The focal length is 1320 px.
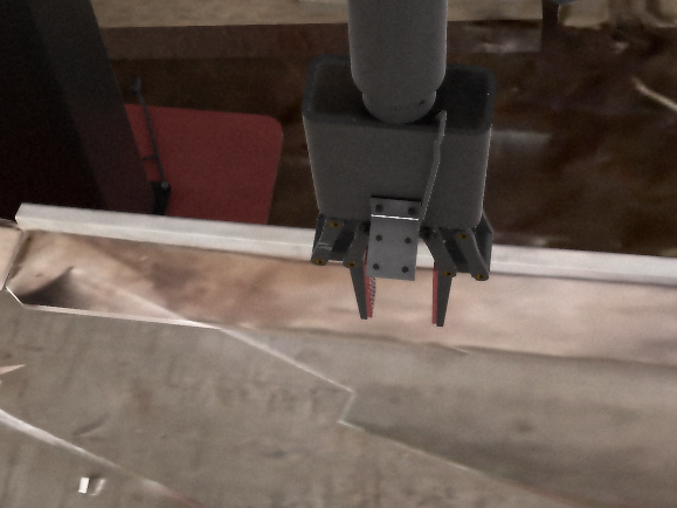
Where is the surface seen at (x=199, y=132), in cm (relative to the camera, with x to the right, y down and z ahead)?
(-20.2, -17.6, 191.6)

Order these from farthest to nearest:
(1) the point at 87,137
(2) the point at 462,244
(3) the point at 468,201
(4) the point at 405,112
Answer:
(1) the point at 87,137 > (2) the point at 462,244 > (3) the point at 468,201 > (4) the point at 405,112

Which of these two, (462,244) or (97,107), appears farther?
(97,107)

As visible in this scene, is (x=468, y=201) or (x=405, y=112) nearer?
(x=405, y=112)

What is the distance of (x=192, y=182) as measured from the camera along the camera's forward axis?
1873mm

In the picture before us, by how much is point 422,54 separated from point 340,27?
4.426 ft

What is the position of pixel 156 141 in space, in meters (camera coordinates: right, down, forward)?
(-0.264, -0.163, 1.913)

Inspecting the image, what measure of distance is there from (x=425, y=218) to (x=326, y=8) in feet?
4.105

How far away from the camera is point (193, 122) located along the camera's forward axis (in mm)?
1926

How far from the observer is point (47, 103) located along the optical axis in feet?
4.667

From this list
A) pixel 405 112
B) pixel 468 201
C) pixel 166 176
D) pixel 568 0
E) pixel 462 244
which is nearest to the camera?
pixel 405 112

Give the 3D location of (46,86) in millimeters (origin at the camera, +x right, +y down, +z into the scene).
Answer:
(-308, -177, 1399)

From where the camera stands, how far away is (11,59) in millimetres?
1362

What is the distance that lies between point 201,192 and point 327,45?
30.8cm

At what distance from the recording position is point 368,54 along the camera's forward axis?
2.005ft

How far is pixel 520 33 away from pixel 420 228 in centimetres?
124.3

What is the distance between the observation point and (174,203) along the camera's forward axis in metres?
1.856

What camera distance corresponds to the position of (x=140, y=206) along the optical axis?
69.82 inches

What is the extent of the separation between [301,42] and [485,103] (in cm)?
133.9

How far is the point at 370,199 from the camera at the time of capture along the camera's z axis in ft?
2.358

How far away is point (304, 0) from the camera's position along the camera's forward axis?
6.310 ft

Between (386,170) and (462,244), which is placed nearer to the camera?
(386,170)

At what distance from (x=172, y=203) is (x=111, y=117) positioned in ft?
0.884
